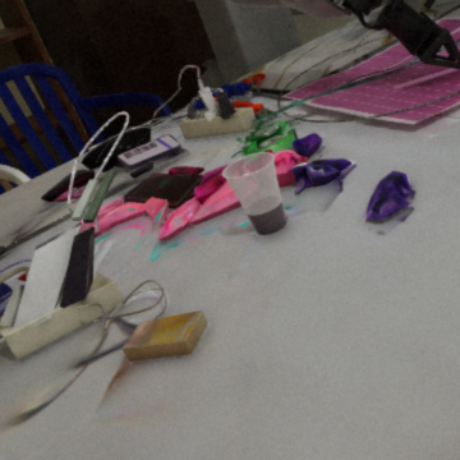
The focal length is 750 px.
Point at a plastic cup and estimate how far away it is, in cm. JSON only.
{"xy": [251, 179], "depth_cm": 96.8}
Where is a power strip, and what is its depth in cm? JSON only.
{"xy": [60, 279], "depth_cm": 94.4}
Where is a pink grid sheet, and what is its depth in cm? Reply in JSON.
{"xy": [377, 91], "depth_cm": 137.5}
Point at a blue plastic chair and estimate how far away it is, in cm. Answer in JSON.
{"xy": [40, 74], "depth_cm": 254.1}
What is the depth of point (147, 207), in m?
1.205
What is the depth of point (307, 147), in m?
1.218
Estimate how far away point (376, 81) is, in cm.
143.7
